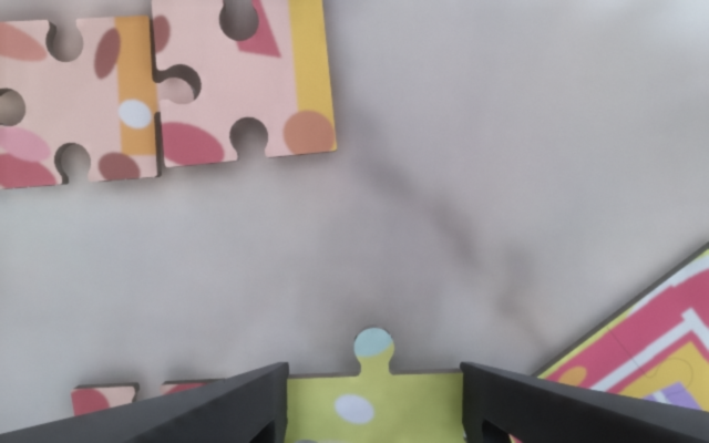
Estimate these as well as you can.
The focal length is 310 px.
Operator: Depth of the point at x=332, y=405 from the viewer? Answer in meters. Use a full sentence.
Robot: The estimated depth of the point at x=332, y=405 from the camera is 0.079 m.
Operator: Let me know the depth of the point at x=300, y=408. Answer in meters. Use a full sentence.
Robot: From the viewpoint of this photo, the point at x=300, y=408 is 0.079 m away.
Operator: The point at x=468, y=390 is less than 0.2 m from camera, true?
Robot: yes
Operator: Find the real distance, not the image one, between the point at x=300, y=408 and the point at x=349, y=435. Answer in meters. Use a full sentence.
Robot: The 3D distance between the point at x=300, y=408 and the point at x=349, y=435 comes to 0.014 m.
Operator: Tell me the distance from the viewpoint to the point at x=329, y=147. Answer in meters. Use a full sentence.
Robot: The distance from the camera to the point at x=329, y=147 is 0.094 m.
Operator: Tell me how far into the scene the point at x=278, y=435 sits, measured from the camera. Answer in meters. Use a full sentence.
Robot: From where the picture was taken, the point at x=278, y=435 is about 0.070 m away.
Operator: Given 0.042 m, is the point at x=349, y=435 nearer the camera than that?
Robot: no
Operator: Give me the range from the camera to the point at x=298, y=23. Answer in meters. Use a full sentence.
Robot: In camera coordinates, the point at x=298, y=23 has a depth of 0.091 m.
